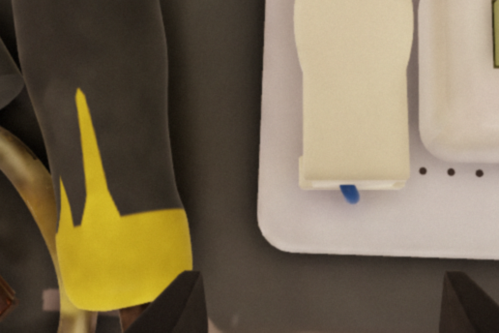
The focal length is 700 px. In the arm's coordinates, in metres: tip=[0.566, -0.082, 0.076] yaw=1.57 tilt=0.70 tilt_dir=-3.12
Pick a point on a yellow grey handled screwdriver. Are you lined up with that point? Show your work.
Yellow grey handled screwdriver: pixel (90, 100)
Where the gripper would land, going straight down: (326, 277)
Offset right in the image ≈ -0.054 m
Offset up in the image ≈ 0.042 m
Image right, in the arm's axes = (cos(yaw), sin(yaw)) = (cos(1.57), sin(1.57)) = (0.001, 1.000)
Image up, in the arm's axes = (-sin(yaw), cos(yaw)) = (-1.000, 0.001)
Move = offset right × image right + offset up × image up = -0.054 × (0.001, 1.000) + 0.042 × (-1.000, 0.001) = (-0.042, -0.054) m
New position = tip + move = (0.566, -0.082) + (-0.042, -0.054) = (0.524, -0.136) m
Distance to move = √((-0.042)² + (-0.054)²) = 0.068 m
Lined up (within 0.02 m)? 0.068 ≥ 0.02, so no
